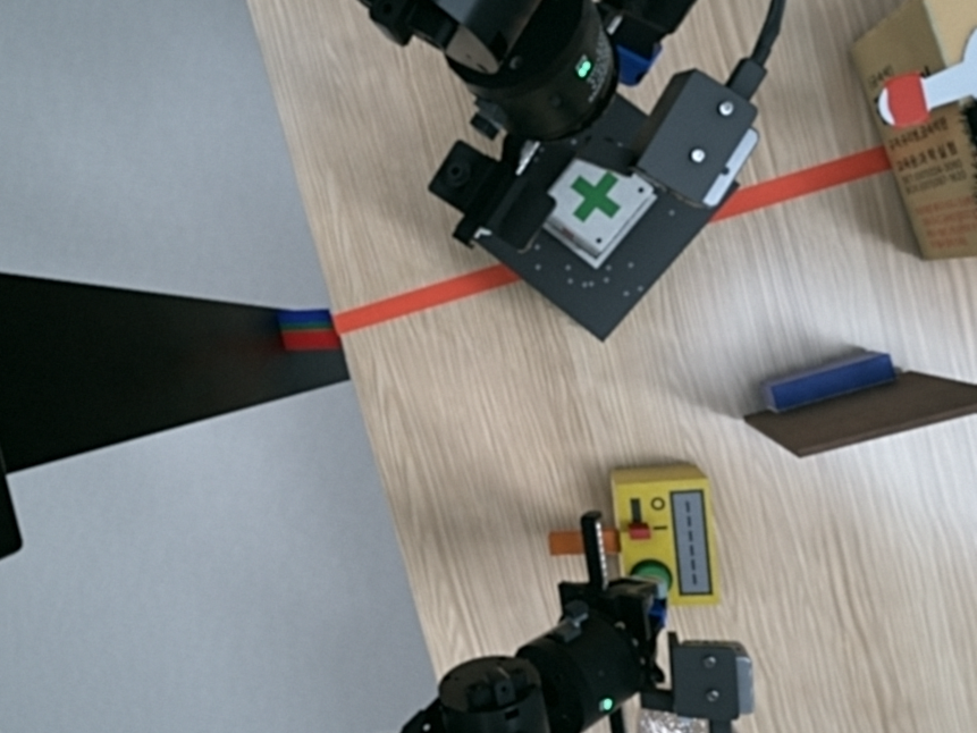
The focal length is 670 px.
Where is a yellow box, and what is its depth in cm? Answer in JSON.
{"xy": [677, 534], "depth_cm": 53.3}
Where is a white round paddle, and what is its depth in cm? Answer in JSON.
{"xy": [915, 104], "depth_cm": 41.3}
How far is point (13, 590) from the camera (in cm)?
170.9
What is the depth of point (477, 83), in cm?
25.6
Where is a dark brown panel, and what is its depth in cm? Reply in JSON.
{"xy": [925, 406], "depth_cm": 42.7}
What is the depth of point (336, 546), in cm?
149.3
